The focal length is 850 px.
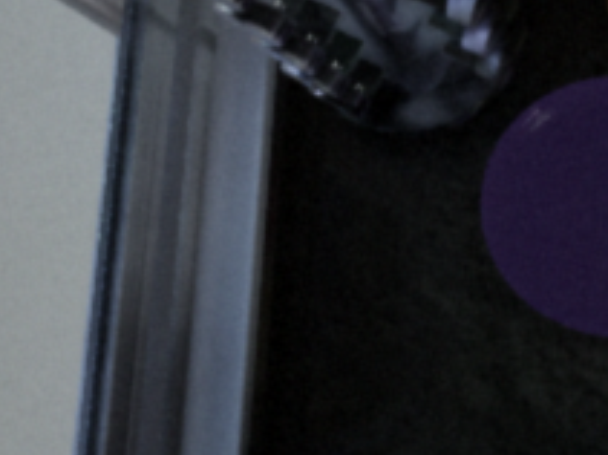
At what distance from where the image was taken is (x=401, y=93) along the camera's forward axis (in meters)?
0.667

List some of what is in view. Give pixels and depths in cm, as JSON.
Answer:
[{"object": "purple plate", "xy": [600, 162], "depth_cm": 63.1}]

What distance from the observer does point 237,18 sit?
45.6cm

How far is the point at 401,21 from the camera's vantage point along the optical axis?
532 millimetres

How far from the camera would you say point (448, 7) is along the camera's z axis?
1.603 feet
